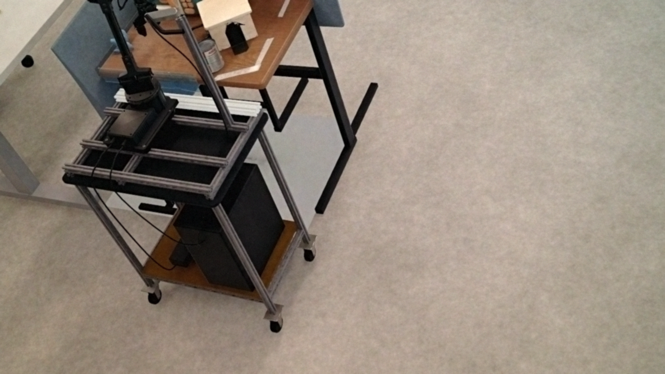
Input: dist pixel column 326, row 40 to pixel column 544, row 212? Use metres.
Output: 1.32 metres.
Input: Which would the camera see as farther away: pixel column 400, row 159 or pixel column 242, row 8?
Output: Pixel column 400, row 159.
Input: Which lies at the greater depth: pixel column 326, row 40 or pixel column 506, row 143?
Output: Pixel column 326, row 40.
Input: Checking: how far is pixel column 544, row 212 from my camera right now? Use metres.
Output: 2.61 metres.
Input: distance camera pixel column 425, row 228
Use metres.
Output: 2.68 metres.
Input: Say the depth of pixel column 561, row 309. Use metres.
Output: 2.37 metres.
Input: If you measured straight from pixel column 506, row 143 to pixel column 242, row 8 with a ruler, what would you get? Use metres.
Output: 1.04 metres.
